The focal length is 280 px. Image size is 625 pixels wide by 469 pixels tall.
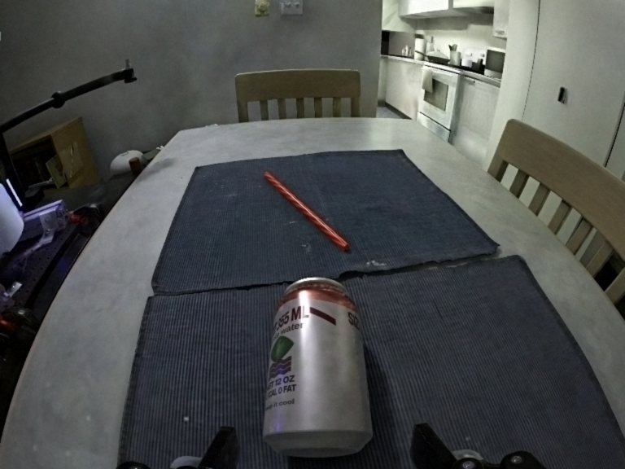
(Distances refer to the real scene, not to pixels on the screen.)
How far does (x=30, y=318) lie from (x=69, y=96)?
0.72 m

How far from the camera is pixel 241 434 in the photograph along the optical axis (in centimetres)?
16.3

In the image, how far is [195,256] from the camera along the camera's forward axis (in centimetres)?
31.5

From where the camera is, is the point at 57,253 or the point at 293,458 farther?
the point at 57,253

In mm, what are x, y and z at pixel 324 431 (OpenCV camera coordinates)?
(6, 98, 117)

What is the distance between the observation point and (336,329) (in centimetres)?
16.9

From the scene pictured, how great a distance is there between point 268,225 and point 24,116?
2.601ft

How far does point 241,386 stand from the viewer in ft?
0.64

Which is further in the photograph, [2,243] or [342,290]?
[2,243]

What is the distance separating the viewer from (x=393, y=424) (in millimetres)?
168

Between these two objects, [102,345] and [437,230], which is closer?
[102,345]

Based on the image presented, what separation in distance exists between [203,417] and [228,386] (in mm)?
33

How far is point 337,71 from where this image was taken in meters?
0.82

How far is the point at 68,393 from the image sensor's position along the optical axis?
16.2 centimetres

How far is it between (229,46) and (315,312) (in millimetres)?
1598

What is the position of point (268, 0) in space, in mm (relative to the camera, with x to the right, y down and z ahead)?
(-232, -1244, 1122)

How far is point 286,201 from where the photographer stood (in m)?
0.41
